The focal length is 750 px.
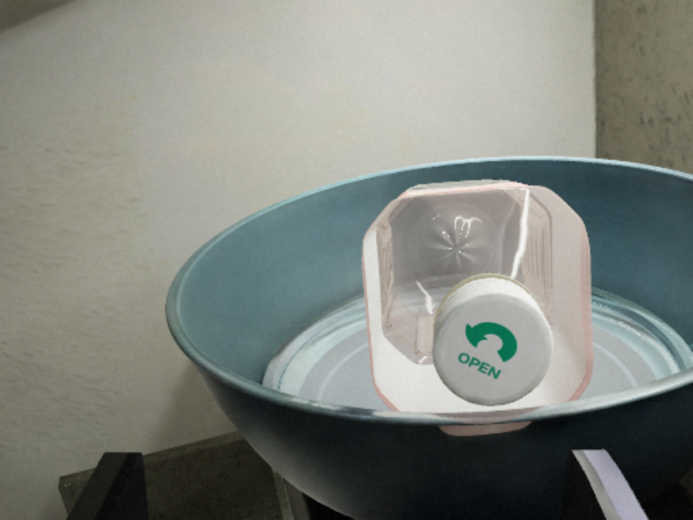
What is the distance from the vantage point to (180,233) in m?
0.695

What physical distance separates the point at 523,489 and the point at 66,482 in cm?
60.3

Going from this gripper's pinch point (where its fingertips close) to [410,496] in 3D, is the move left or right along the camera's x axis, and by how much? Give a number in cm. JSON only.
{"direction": "right", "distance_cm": 2.1}

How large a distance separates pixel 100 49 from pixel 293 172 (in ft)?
0.640

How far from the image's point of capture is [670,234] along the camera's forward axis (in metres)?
0.432

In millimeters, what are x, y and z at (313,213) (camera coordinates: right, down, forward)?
(-21, -30, 489)

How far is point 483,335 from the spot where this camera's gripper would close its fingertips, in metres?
0.048

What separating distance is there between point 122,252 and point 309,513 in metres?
0.372

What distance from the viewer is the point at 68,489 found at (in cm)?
74.3

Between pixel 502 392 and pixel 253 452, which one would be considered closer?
pixel 502 392

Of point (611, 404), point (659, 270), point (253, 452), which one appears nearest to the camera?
point (611, 404)

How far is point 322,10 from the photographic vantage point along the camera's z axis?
65.4 cm

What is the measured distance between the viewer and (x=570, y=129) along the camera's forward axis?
75.4cm

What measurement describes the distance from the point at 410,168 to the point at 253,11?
23.5cm

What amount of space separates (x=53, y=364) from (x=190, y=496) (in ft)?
0.649

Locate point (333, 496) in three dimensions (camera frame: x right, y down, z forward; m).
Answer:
(-0.005, 0.094, 0.301)

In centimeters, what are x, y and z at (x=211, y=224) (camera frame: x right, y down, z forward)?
(-12.5, -3.3, 69.9)

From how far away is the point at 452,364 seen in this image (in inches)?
7.68

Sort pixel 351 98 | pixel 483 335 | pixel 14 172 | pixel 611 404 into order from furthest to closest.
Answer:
pixel 351 98
pixel 14 172
pixel 611 404
pixel 483 335

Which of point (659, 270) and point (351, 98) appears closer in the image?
point (659, 270)

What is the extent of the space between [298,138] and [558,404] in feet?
1.598

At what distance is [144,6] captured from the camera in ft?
2.029

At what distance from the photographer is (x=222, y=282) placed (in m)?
0.428

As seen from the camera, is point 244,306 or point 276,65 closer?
point 244,306

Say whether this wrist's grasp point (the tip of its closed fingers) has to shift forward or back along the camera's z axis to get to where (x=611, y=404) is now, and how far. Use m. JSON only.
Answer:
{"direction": "forward", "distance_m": 0.071}

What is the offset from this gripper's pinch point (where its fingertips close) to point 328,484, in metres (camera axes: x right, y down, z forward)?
(-0.009, 0.044, 0.126)

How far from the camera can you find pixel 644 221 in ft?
1.469
